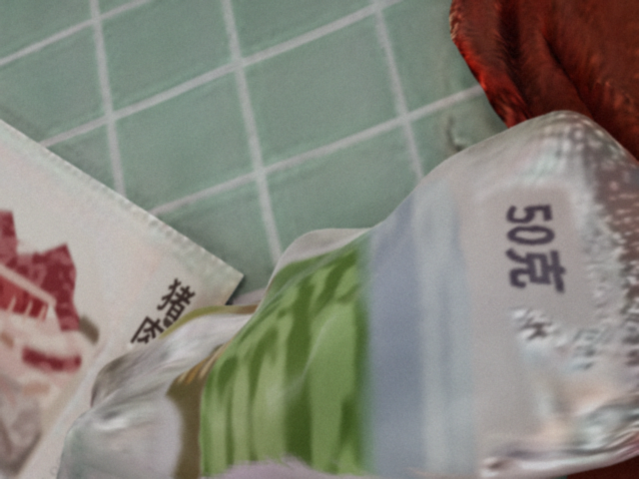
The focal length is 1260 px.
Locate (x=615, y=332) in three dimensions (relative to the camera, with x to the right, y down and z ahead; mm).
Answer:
(66, 21, 281)

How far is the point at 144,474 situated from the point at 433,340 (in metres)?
0.080

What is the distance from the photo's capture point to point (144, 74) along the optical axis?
411 mm

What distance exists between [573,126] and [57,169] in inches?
7.32

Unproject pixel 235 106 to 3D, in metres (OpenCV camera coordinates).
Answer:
(-0.026, -0.041, 0.392)

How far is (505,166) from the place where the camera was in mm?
289

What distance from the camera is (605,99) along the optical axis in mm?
332

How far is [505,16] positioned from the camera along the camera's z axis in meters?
0.359

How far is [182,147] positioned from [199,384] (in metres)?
0.122

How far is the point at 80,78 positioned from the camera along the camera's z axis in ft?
1.379

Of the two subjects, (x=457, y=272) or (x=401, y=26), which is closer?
(x=457, y=272)

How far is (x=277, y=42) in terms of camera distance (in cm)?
39.3

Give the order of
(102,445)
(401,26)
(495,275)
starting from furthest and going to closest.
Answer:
(401,26) > (102,445) > (495,275)

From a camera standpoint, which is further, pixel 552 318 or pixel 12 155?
pixel 12 155

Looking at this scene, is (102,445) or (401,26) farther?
(401,26)

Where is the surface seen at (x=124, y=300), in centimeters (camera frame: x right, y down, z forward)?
(-5.9, 1.9, 38.3)

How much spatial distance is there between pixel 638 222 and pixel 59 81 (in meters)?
0.218

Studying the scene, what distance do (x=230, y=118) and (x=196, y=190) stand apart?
0.081 feet

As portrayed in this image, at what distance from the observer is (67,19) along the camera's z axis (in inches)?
16.99

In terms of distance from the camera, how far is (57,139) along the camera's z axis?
1.367 feet

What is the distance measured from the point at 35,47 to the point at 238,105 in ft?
0.286

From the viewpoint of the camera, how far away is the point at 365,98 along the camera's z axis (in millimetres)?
374

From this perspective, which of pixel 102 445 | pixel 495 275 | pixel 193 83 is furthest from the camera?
pixel 193 83
